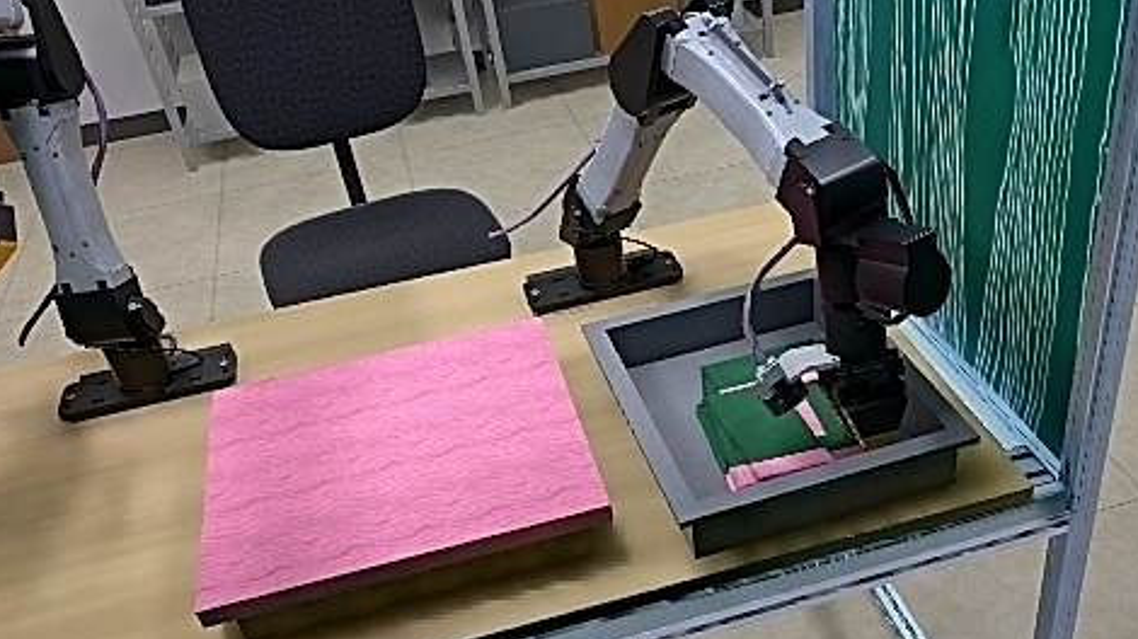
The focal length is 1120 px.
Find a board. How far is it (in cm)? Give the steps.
Pixel: (456, 419)
Edge pixels: (201, 526), (580, 426)
Size in the image = √((580 − 201)² + (526 − 426)²) = 392 px
Actual size ≈ 36.0 cm
Distance = focal length × actual size ÷ size in the image = 1120 × 36.0 ÷ 392 = 102.9 cm
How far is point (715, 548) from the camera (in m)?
1.026
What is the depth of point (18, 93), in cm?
112.7
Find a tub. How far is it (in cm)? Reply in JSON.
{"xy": [674, 335], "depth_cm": 126.9}
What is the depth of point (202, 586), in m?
0.956
